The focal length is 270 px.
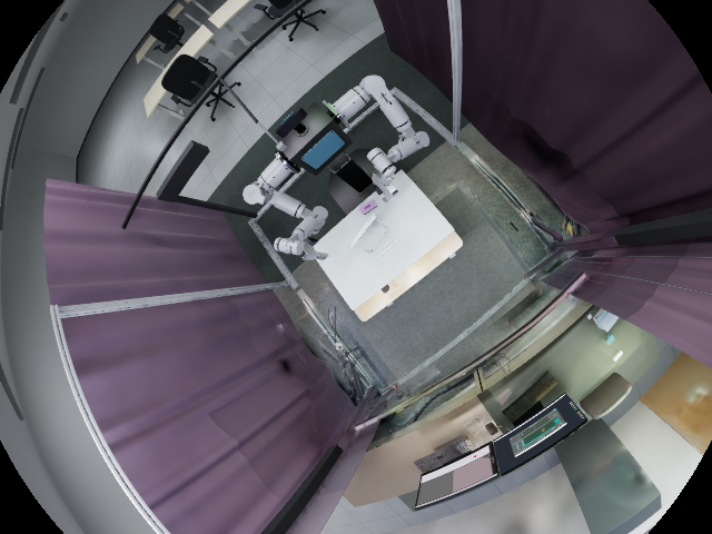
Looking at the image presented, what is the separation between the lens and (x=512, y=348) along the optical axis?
1.958 metres

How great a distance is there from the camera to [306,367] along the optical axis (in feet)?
7.469

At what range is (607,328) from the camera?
105.6 cm

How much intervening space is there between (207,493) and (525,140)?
9.310 ft

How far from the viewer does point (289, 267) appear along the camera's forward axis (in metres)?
2.598

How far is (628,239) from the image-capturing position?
0.842 metres

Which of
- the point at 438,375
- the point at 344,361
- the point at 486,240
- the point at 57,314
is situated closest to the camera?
the point at 57,314

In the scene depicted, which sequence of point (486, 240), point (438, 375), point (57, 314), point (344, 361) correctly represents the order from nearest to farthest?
point (57, 314) → point (486, 240) → point (438, 375) → point (344, 361)

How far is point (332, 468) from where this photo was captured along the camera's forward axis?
1314 millimetres

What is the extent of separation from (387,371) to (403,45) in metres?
3.016

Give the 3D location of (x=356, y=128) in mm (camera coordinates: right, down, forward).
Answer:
(5, -1312, 2357)

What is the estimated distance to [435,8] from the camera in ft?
3.578

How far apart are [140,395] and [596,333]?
258.2 centimetres

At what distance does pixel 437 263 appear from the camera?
1574 mm

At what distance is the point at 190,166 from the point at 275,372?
165.0cm

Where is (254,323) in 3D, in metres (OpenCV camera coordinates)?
(-0.834, 0.460, 2.097)

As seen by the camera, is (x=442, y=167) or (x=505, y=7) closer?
(x=505, y=7)

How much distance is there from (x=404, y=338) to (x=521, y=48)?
7.285ft

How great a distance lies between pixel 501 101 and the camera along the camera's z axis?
136.2cm

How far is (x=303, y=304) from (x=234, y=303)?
700 millimetres

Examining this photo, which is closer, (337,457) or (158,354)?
(158,354)

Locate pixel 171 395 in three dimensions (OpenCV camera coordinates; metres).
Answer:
(-1.024, 0.715, 1.157)

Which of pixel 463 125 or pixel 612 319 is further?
pixel 463 125
